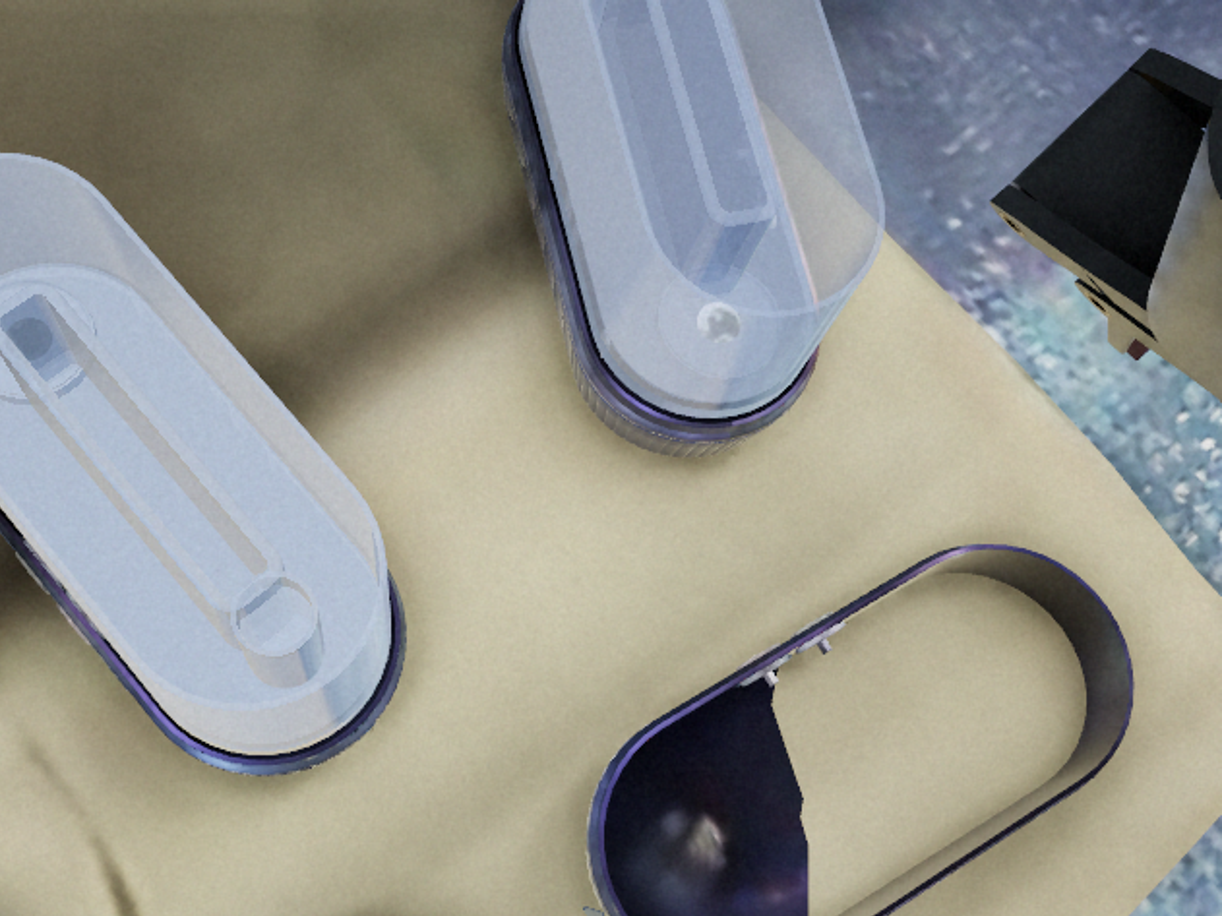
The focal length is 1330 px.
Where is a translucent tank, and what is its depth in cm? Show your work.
Position in the image: (725, 281)
Opposite edges: (563, 226), (867, 144)
Span in pixels = sqrt((867 - 563)^2 + (226 - 144)^2) = 315 px
Actual span ≈ 9.3 cm
Depth = focal length * actual span / span in pixels = 1330 * 9.3 / 315 = 39.3 cm
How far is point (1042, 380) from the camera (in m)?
0.45
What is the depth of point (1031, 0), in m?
0.49
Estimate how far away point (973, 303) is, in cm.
45.6
